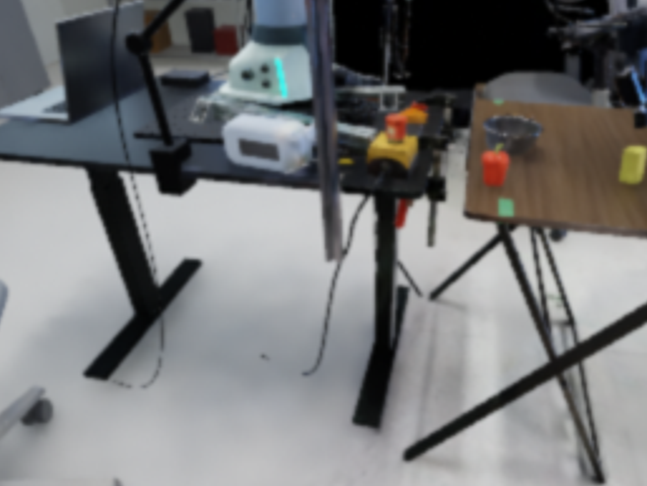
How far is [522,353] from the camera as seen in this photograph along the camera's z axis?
1483mm

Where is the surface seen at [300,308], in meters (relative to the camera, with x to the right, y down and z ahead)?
(-0.062, 0.245, 1.725)

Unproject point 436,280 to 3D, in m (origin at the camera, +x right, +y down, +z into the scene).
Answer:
(0.437, 0.159, 1.825)

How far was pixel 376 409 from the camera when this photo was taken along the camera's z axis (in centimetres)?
127.8

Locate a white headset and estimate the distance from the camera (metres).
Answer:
[273,147], 0.947 metres

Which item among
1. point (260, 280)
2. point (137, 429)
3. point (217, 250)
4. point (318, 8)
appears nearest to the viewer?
point (318, 8)

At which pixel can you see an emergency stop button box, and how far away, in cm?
(404, 159), 91.1 cm

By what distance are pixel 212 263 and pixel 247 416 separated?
0.780 m

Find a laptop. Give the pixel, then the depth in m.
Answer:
(94,59), 1.254 m

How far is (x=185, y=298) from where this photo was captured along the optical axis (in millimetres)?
1804

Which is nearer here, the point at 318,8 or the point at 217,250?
the point at 318,8

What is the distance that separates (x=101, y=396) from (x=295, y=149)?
972 mm

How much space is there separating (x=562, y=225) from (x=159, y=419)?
1.122 m

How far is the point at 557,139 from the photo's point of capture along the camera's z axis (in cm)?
108.6

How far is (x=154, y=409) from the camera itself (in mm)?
1384

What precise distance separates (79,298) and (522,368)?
151.3 centimetres

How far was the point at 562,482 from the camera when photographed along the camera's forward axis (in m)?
1.112

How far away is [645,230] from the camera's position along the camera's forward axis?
0.758 m

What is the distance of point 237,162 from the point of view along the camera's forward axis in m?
1.004
